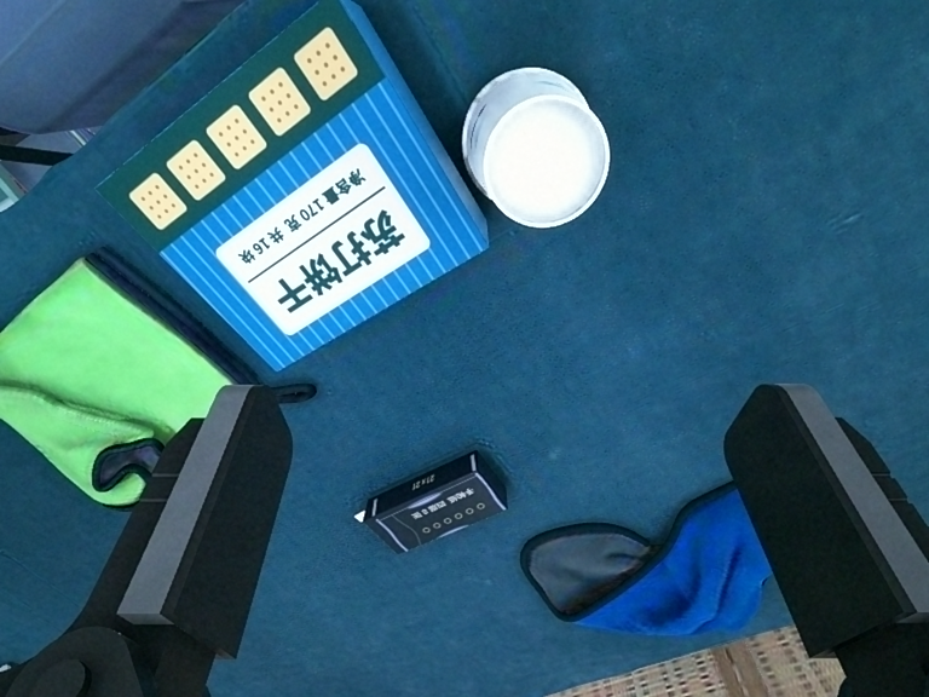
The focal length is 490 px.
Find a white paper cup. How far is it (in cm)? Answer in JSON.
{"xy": [542, 153], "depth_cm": 20.8}
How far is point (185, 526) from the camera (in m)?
0.064
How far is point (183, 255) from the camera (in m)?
0.272
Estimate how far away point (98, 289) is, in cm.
33.2
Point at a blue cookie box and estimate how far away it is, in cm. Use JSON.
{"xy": [276, 159], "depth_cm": 24.7}
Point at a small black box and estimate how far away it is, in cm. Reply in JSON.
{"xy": [437, 502], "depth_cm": 40.6}
